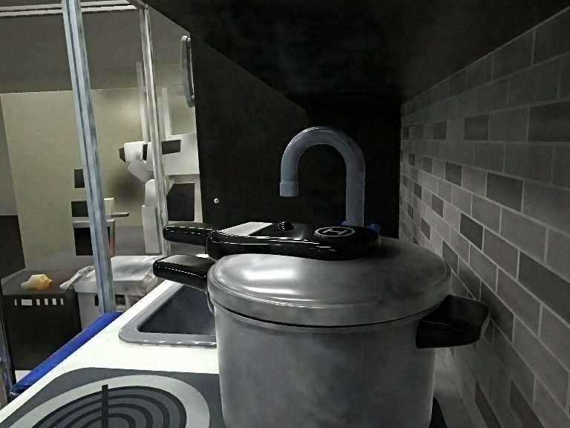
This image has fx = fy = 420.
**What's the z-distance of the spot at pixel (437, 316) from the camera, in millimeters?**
193 millimetres

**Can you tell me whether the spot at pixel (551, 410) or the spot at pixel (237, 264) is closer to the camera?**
the spot at pixel (551, 410)

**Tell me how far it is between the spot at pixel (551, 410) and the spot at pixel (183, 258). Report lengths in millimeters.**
231 millimetres

